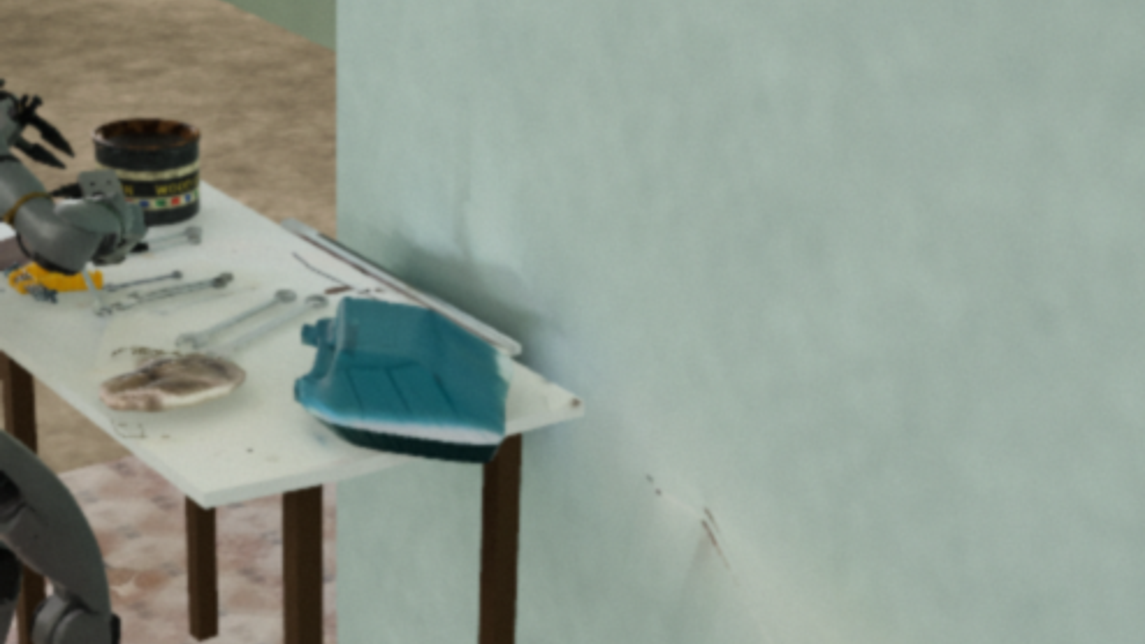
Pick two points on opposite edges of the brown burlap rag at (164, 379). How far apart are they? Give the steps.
Actual span ≈ 16.9 cm
Edges: (104, 379), (245, 379)
Span in pixels = 245 - 104 = 141 px
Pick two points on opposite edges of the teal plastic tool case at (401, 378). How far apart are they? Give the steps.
Actual span ≈ 24.0 cm
Edges: (313, 365), (507, 394)
Span in pixels = sqrt((507 - 313)^2 + (394 - 365)^2) = 196 px
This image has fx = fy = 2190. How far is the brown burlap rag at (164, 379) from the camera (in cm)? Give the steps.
Distance from the camera = focal length * actual span / span in pixels = 2190 * 16.9 / 141 = 262.5 cm
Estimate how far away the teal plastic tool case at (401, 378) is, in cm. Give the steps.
Distance from the camera = focal length * actual span / span in pixels = 2190 * 24.0 / 196 = 268.2 cm
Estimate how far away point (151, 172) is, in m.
3.165
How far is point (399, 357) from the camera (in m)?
2.594
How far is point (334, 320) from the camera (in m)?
2.745
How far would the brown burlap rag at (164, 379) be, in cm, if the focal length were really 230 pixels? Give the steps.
Distance from the camera = focal length * actual span / span in pixels = 230 * 16.9 / 141 = 27.6 cm
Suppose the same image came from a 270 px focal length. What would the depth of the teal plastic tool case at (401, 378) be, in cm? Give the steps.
Distance from the camera = focal length * actual span / span in pixels = 270 * 24.0 / 196 = 33.1 cm
